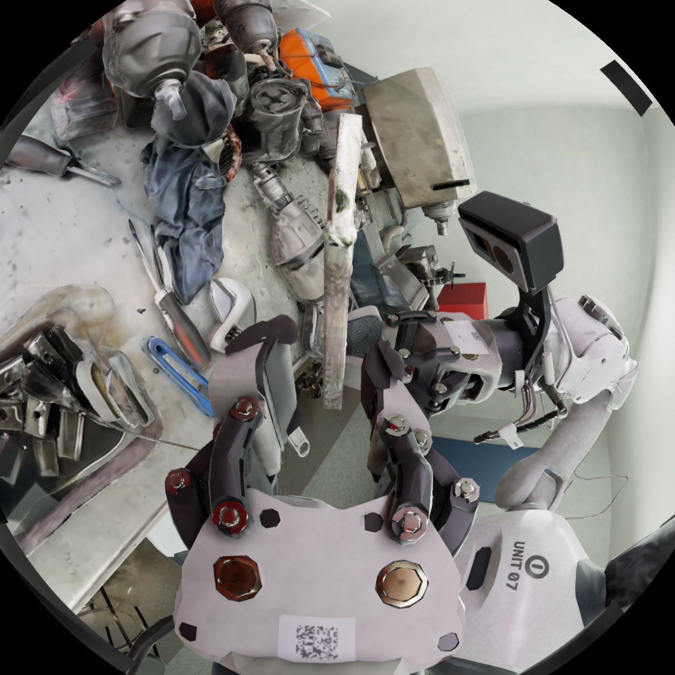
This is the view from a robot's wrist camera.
Estimate the real-world distance between the dark blue rag at (177,160) and pixel (312,99). Tell me briefly.
Answer:
A string stretched from the dark blue rag at (177,160) to pixel (312,99) would measure 283mm.
Give me the depth of pixel (263,300). Tell me briefly.
Answer:
The z-distance from the camera to pixel (263,300) is 406mm.
I'd like to know which is nearer the camera: the dark blue rag at (177,160) or pixel (345,299). Tell me briefly.
Answer:
Of the dark blue rag at (177,160) and pixel (345,299), nearest the camera position is pixel (345,299).
What's the camera's distance to pixel (61,249)? Tell me briefly.
Answer:
Pixel (61,249) lies at roughly 168mm from the camera.
Is the separation between pixel (312,99) and the camera under 600mm?
Answer:
Yep
the depth at pixel (198,440)? Tell me briefly.
Answer:
From the viewpoint of this photo, pixel (198,440) is 313mm away.
